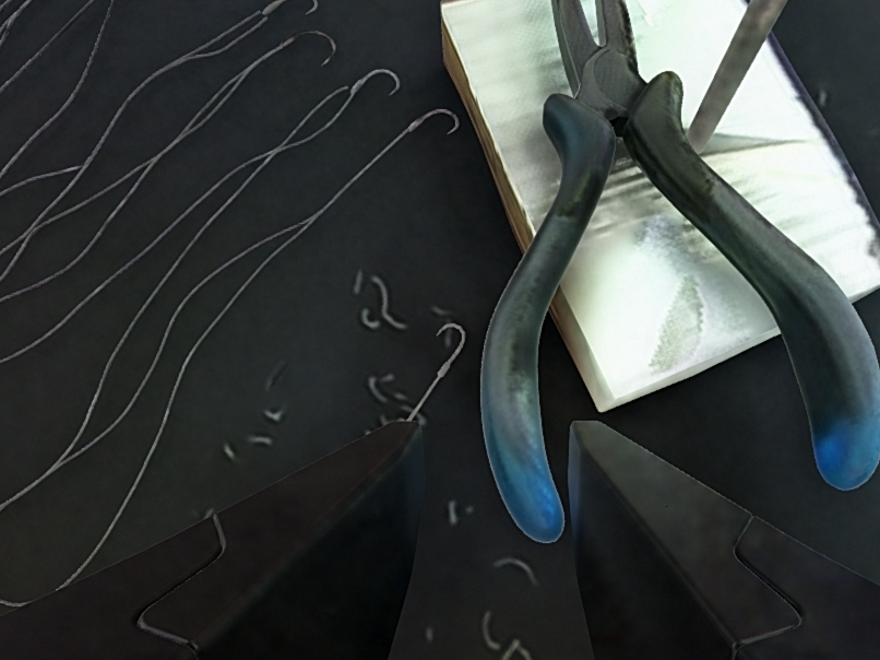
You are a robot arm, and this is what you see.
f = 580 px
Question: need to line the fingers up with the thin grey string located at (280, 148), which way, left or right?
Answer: Left

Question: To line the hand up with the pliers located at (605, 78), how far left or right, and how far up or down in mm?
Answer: Right: 21mm / up: 55mm

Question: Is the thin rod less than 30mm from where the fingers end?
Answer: No

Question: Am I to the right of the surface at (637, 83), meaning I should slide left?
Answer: No

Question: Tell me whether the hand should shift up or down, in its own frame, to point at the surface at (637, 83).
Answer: Up

